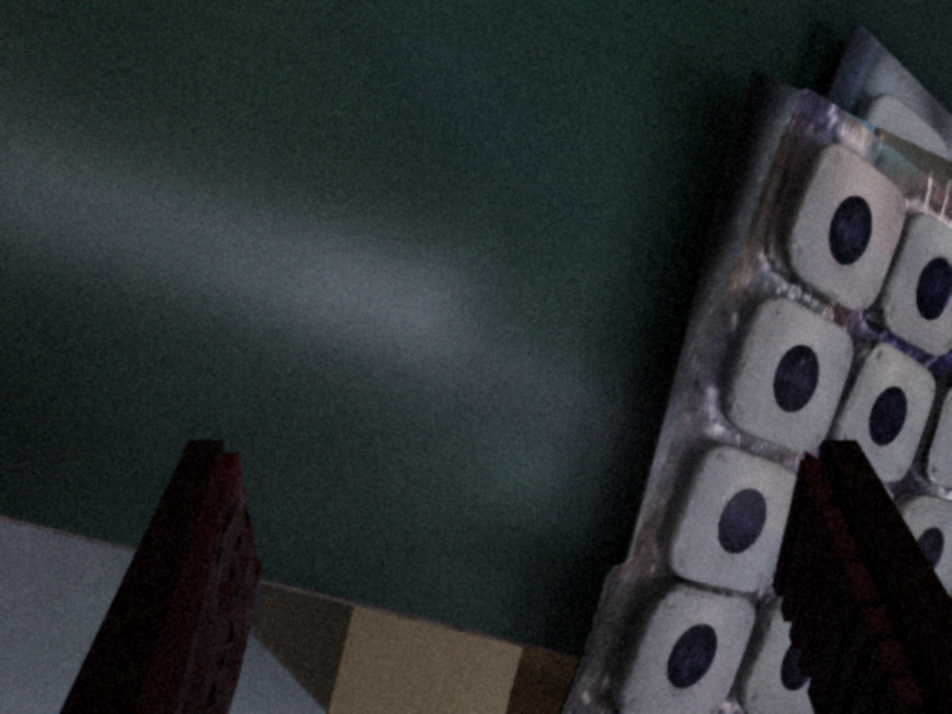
Query: How far does the TCP still need to travel forward to reach the level of the surface at <689, 76>?
Result: About 17.8 cm along the axis.
Query: Should the TCP slide left or right to align with the surface at <689, 76>?
Result: Easy: right.
Query: Must the end effector translate rightward to align with the surface at <647, 57>?
Result: Yes
Query: How far is the surface at <762, 527> from the end of the gripper fingers?
Result: Something like 17.4 cm.
Query: How far must you still advance to be level with the surface at <647, 57>?
Result: About 17.1 cm along the axis.
